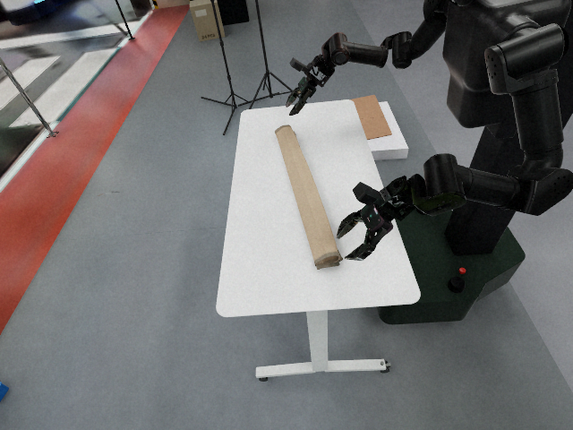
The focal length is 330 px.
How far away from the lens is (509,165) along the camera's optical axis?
3.881 ft

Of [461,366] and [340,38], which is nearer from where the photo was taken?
[340,38]

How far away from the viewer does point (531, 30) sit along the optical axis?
2.436 feet

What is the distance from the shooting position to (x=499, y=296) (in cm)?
173.5

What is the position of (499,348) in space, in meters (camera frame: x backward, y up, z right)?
(-1.562, -0.626, 1.001)

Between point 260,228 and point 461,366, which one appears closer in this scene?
point 260,228

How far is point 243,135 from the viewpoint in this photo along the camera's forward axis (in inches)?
63.76

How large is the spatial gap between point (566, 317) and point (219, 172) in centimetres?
237.0

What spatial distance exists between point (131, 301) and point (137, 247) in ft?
1.380

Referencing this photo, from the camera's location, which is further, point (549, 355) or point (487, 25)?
point (549, 355)

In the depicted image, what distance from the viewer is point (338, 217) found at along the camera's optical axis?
46.84 inches

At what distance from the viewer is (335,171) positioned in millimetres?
1367

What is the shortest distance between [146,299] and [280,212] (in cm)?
121.0

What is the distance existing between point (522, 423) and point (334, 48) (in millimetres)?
1700

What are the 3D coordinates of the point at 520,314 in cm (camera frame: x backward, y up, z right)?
(-165.6, -49.8, 116.8)

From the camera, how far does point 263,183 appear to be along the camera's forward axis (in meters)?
1.359

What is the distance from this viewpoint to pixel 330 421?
143.9 centimetres

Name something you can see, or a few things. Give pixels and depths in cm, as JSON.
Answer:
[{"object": "brown towel", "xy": [319, 224], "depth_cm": 113.8}, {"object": "white box", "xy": [395, 143], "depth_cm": 256.3}]
